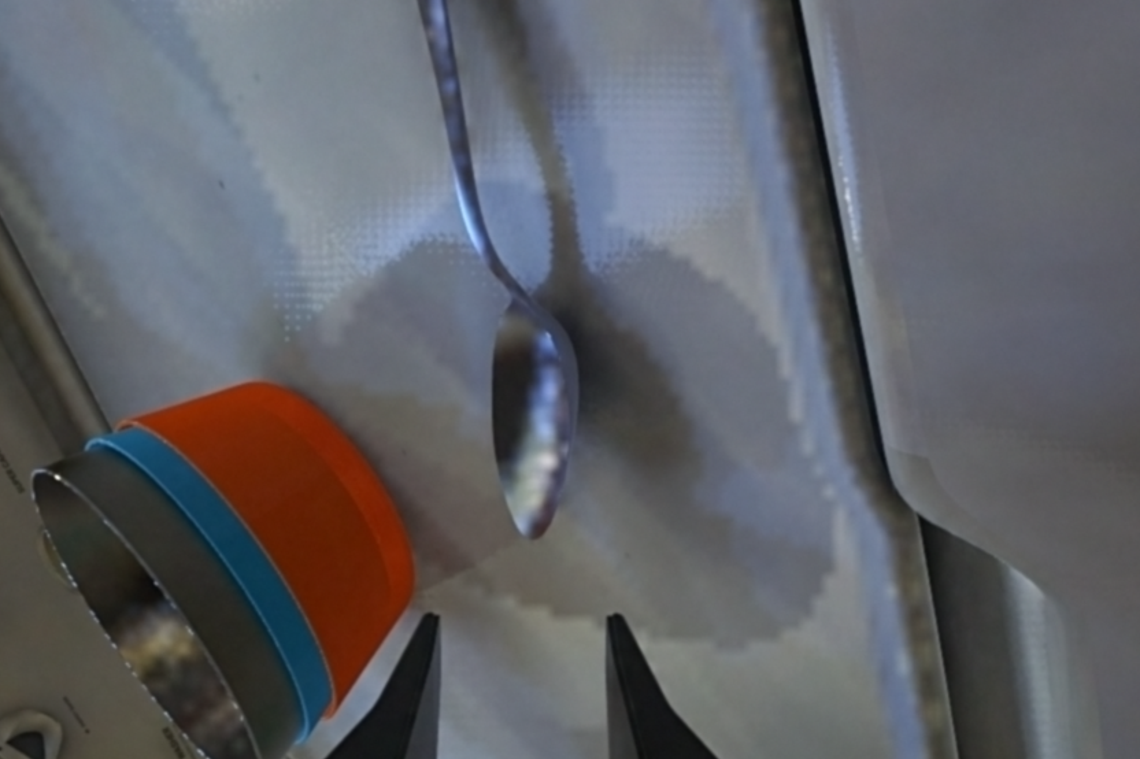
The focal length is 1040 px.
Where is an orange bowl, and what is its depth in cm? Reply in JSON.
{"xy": [313, 521], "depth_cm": 31.1}
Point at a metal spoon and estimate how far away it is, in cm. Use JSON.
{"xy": [548, 429], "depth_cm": 23.6}
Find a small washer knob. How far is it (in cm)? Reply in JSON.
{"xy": [39, 747], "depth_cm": 57.5}
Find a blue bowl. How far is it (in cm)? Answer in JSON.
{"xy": [274, 610], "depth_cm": 29.5}
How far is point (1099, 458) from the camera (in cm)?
15.1
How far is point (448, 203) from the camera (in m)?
0.236
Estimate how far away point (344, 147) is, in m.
0.256
